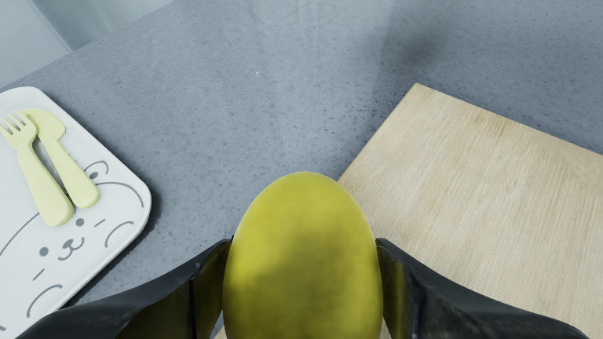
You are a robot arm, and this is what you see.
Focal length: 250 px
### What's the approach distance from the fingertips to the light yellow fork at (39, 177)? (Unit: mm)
94

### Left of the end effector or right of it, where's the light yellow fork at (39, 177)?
left

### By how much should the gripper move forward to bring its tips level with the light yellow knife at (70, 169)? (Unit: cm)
10.4

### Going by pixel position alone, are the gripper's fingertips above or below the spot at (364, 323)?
Above

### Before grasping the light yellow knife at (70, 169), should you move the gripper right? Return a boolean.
False

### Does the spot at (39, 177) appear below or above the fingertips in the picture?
Above

